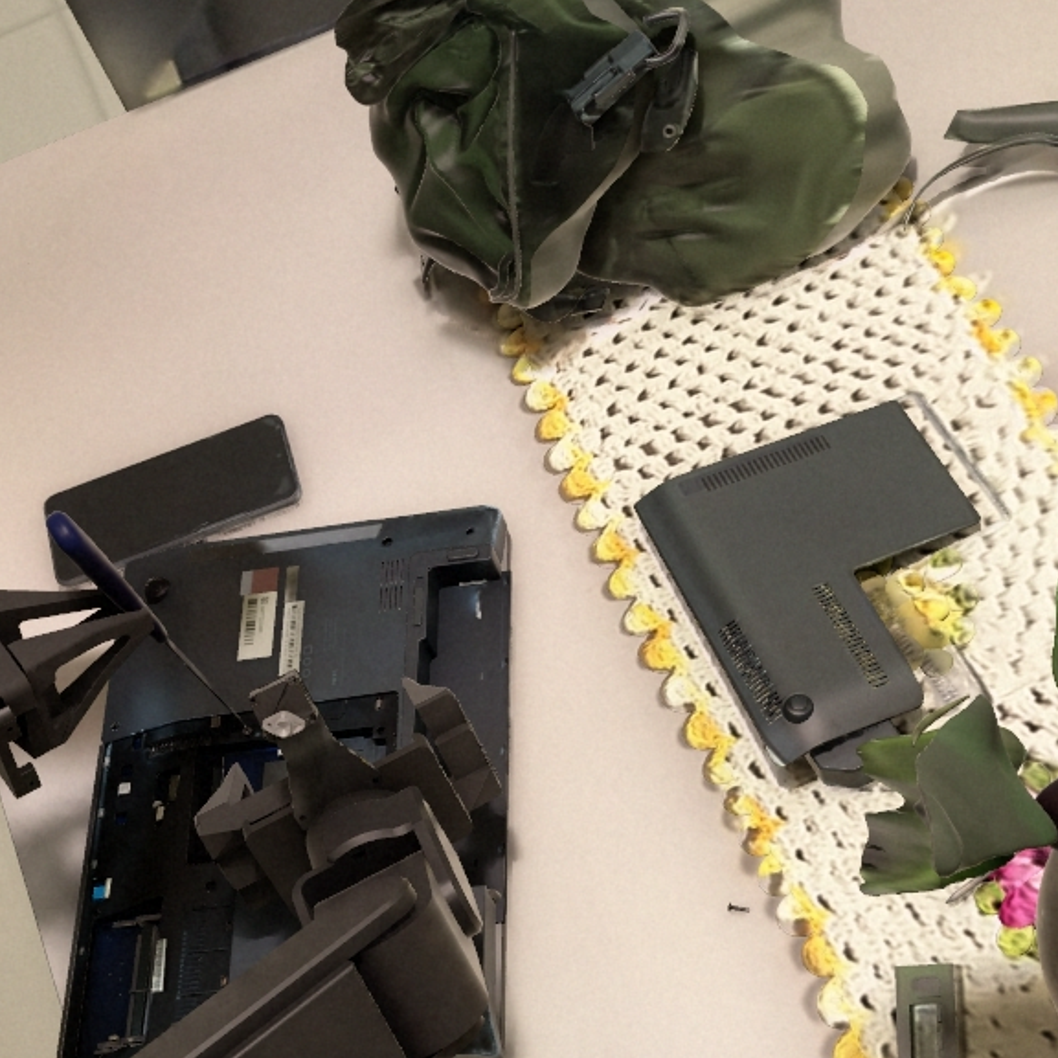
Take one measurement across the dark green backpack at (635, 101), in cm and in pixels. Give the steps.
Actual span ~ 33.6 cm
Endpoints: (356, 101), (898, 101)
Span in pixels = 898 - 356 = 542 px
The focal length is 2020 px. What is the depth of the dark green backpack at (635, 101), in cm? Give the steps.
Depth = focal length * actual span / span in pixels = 2020 * 33.6 / 542 = 125.2 cm
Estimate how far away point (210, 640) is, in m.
1.198
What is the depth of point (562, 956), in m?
1.088
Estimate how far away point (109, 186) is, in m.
1.476
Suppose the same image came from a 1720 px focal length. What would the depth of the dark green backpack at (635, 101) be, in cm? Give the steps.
Depth = focal length * actual span / span in pixels = 1720 * 33.6 / 542 = 106.6 cm
